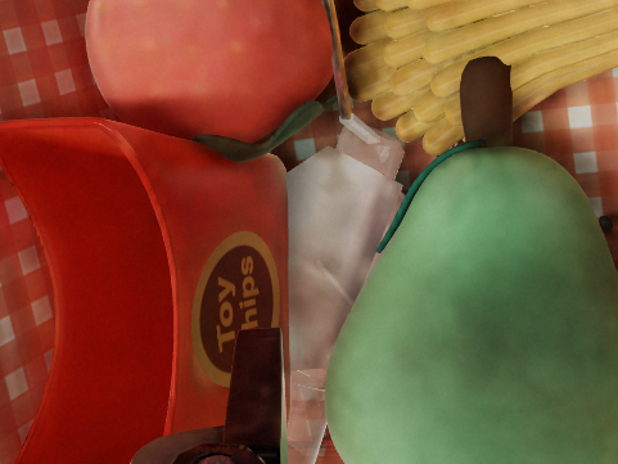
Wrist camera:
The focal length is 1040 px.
Compute the norm of the vector from the pear plushie at (472, 423) to the red plush fruit at (220, 28). Answer in inches.

~3.4 inches

Find out if the spot at pixel (501, 134) is farther than 6 inches from the camera

Yes

Depth of the red plush fruit at (220, 28) from the viewer (inches)?

~7.6 inches

Quick one: depth of the pear plushie at (472, 423) (inches)?

~7.6 inches

How far are the spot at pixel (129, 419) and the spot at pixel (116, 246) from each other (inches)?

~1.5 inches

